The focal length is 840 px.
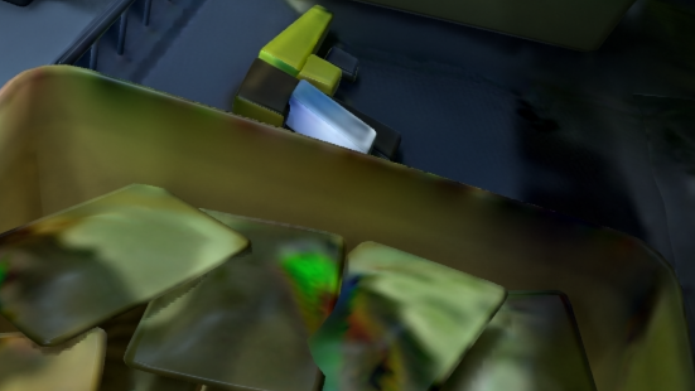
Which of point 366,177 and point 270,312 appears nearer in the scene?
point 270,312

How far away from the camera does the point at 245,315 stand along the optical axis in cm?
20.9

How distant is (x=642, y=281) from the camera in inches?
9.90

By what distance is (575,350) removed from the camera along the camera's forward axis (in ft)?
0.764

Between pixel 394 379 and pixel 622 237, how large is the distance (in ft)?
0.302

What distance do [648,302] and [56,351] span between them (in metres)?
0.165

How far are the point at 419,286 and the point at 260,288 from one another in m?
0.045

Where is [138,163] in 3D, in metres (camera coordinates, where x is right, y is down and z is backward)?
(-0.063, -0.010, -0.251)

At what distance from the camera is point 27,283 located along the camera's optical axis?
0.204m

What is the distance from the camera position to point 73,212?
0.776 feet

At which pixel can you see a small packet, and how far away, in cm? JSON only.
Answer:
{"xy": [366, 361], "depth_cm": 20.3}

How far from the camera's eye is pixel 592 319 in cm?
26.4

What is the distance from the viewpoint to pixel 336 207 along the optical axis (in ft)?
0.827

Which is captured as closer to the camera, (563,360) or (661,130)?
(563,360)

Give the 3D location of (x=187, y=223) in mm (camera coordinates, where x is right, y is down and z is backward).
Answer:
(-46, 8, -239)

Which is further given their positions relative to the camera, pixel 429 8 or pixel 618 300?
pixel 429 8

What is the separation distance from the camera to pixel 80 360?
190 millimetres

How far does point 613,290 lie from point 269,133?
0.376 ft
